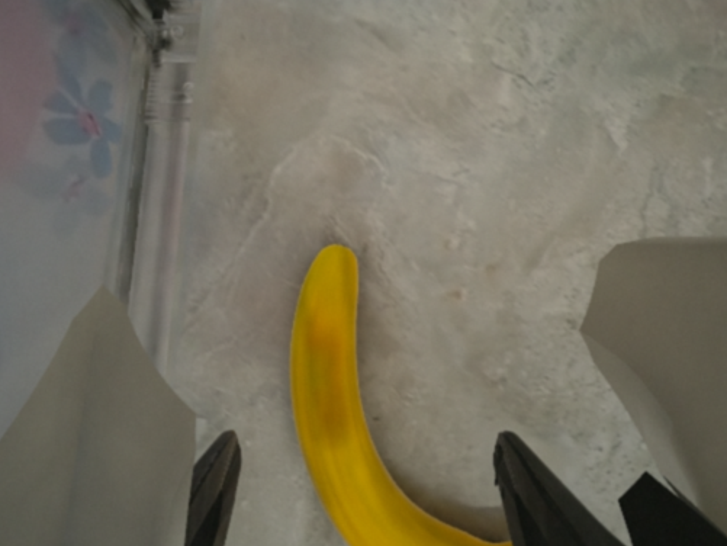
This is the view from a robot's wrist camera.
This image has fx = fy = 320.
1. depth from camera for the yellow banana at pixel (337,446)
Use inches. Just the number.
5.5
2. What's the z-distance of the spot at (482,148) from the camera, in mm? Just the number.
188
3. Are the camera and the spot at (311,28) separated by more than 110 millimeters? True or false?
true
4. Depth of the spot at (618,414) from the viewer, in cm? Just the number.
17.4
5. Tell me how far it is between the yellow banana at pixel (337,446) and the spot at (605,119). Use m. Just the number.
0.231
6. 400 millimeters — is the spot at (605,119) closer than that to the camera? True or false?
true
